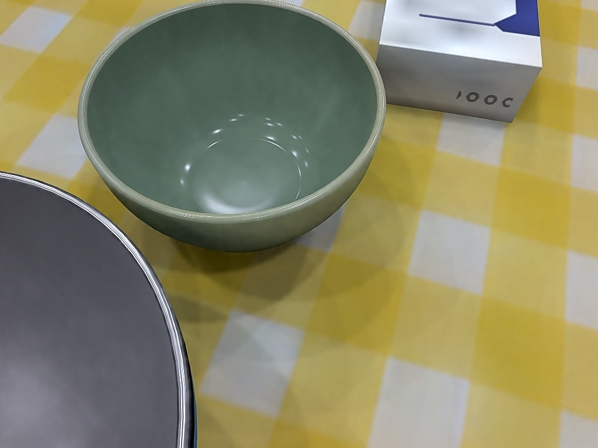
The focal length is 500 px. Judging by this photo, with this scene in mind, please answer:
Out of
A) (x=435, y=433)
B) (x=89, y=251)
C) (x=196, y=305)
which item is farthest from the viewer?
(x=196, y=305)

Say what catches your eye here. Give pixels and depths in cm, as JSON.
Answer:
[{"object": "green ceramic bowl", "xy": [237, 127], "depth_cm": 20.3}]

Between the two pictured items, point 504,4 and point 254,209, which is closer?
point 254,209

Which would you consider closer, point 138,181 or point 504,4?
point 138,181

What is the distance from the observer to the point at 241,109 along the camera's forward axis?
0.664 ft

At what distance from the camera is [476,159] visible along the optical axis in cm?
20.5

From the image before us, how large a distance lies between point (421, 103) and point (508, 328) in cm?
10.2

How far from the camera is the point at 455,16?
20.4 cm

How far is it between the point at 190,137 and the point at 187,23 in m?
0.043

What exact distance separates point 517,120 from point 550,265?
7.1 cm

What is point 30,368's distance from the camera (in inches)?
5.78

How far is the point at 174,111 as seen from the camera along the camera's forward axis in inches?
7.52

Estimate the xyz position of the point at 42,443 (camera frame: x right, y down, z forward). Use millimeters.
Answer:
(-74, 63, 143)

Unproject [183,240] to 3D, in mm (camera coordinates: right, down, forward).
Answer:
(-34, 5, 145)

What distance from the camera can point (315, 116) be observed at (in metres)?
0.193

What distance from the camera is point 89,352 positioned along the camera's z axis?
14.3cm

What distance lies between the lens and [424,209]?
192 mm

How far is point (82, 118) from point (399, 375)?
12.5 cm
